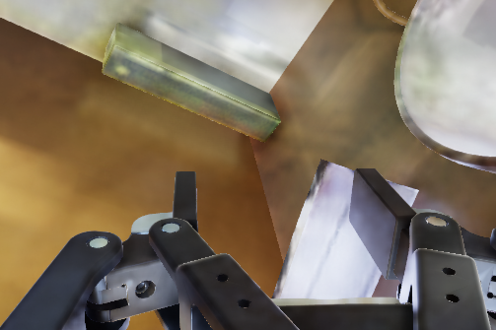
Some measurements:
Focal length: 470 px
[request] How far ahead along the tool axis is the long thin box seen at (248,108) from the TCP (cm)?
[reply] 15.4 centimetres
[request] Tell me if the tool tip is pointed at the long thin box seen at (248,108) with no more than 3 centimetres of miss. Reply YES or NO.
[reply] YES
[request] Operator question: how far should I jog the arm left/right and up/down to center on the surface at (277,245) (cm)?
[reply] Right by 2.2 centimetres, then down by 7.8 centimetres
